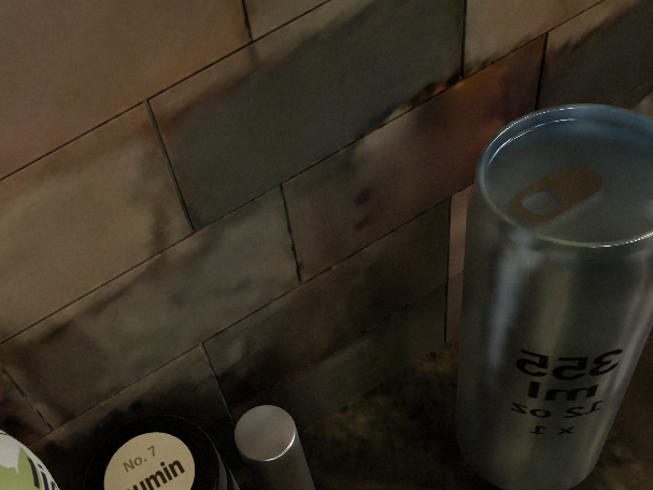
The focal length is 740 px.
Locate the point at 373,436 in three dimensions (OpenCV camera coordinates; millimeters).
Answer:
(20, 85, 327)

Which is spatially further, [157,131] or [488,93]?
[488,93]

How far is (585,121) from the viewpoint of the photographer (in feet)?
0.729

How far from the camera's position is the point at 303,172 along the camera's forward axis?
0.230m

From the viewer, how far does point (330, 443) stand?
326 mm

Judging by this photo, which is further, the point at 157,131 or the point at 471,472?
the point at 471,472

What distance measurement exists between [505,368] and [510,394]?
1.4cm

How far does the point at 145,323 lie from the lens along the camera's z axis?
22.9 cm

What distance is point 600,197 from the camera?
20.4 cm

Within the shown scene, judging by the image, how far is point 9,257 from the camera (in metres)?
0.184

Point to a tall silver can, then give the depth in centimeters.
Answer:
[573, 247], 18.9 centimeters

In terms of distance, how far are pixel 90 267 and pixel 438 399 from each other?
0.187m

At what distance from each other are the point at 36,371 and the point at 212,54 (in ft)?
0.356

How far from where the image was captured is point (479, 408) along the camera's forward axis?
268 millimetres

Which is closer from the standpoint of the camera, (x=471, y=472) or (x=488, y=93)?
(x=488, y=93)

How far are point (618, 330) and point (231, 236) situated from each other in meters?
0.111

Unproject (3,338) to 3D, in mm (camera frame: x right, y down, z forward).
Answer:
(-93, 27, 199)

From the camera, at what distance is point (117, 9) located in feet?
0.536
